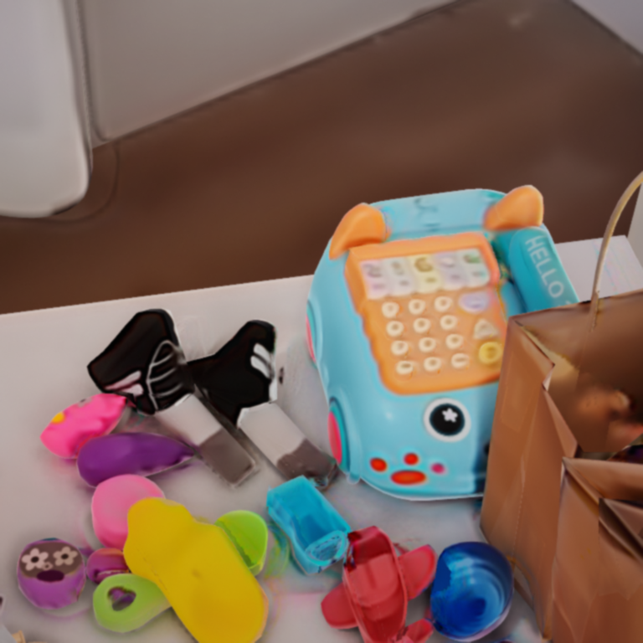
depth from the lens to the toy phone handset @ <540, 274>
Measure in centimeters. Seen from the camera, the toy phone handset @ <540, 274> lies at a depth of 84 cm.
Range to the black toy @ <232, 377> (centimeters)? Seen from the camera, the black toy @ <232, 377> lies at a depth of 86 cm.
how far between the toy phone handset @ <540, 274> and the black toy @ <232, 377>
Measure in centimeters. The black toy @ <232, 377> lies at a distance from the toy phone handset @ <540, 274> of about 17 cm.
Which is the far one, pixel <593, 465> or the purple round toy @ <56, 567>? From the camera's viewpoint, the farther of pixel <593, 465> and the purple round toy @ <56, 567> is the purple round toy @ <56, 567>.
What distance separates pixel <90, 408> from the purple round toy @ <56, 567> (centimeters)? The estimated distance from the purple round toy @ <56, 567> to pixel <90, 408> is 9 cm.
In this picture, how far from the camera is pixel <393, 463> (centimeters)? The distance between the lens and pixel <393, 463> is 81 cm.
